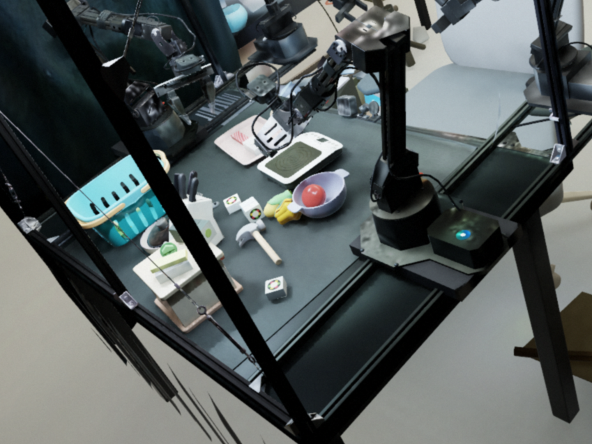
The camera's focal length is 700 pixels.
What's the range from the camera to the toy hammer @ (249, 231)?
That's 1.5 metres.
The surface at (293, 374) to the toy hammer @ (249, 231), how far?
Approximately 0.4 metres.
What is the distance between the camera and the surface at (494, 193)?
The camera is 1.4 metres from the surface at (494, 193).
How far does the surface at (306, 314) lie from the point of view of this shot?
1.3 metres.
